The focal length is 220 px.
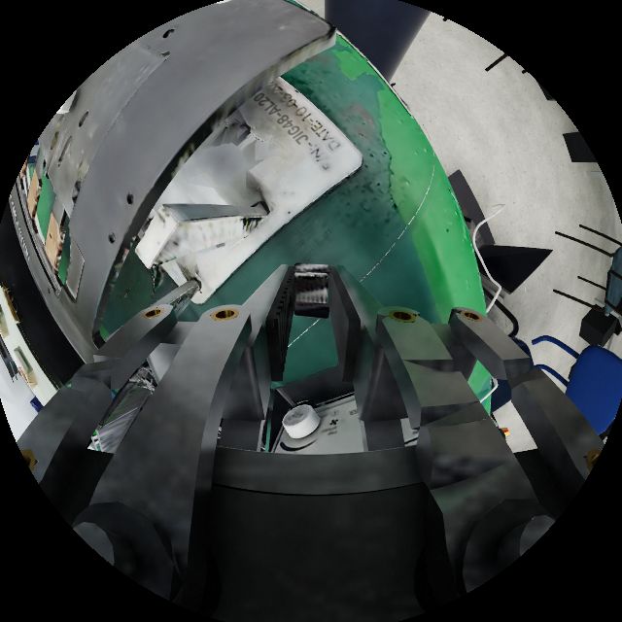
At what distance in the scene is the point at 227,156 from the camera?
0.120 m

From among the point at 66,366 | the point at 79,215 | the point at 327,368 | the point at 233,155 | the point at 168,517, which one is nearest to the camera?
the point at 168,517

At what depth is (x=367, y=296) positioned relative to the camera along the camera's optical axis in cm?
6.7

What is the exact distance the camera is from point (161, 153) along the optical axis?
1.37 inches

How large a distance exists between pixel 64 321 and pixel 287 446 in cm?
16.8

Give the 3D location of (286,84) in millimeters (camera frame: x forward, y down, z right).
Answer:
(95, -156, -17)

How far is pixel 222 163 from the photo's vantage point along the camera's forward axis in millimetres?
122

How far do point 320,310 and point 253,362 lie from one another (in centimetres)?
7.1

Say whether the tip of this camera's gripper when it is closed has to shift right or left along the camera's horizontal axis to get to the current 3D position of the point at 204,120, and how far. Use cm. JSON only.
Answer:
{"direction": "left", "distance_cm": 2.4}

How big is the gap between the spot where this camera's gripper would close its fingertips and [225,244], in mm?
79

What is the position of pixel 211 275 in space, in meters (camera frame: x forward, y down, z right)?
(0.158, -0.027, -0.076)

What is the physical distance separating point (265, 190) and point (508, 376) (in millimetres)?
153

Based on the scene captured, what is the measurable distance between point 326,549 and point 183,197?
0.615 feet

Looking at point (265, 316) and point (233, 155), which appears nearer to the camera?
point (265, 316)

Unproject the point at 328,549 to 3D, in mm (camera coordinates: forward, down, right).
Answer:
(11, 20, 2)

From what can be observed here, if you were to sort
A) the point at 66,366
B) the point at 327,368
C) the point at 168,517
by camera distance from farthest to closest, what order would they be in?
the point at 327,368, the point at 66,366, the point at 168,517

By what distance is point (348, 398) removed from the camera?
173 mm

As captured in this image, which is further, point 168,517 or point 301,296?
point 301,296

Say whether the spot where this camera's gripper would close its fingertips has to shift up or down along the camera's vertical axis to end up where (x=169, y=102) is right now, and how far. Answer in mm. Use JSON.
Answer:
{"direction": "up", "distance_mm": 38}

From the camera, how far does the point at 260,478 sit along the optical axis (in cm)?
1.8

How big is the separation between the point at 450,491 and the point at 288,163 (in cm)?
16.0

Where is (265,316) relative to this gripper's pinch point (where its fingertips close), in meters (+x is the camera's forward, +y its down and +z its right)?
(-0.058, 0.014, -0.012)

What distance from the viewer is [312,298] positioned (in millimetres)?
115

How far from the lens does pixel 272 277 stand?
8.7 centimetres

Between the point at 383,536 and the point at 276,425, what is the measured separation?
188 mm

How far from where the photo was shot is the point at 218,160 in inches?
4.78

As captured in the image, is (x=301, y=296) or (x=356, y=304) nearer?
(x=356, y=304)
